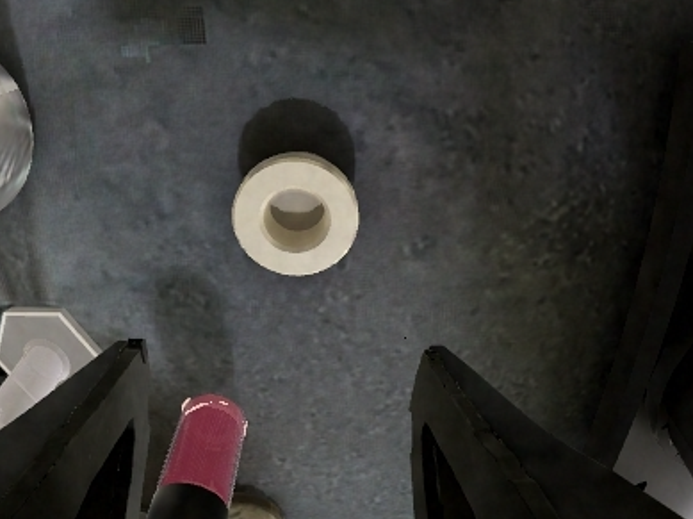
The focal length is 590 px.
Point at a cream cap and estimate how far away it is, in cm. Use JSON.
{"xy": [277, 227], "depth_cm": 16.8}
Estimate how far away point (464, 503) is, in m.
0.08
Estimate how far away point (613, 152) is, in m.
0.16
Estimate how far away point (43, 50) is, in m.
0.16
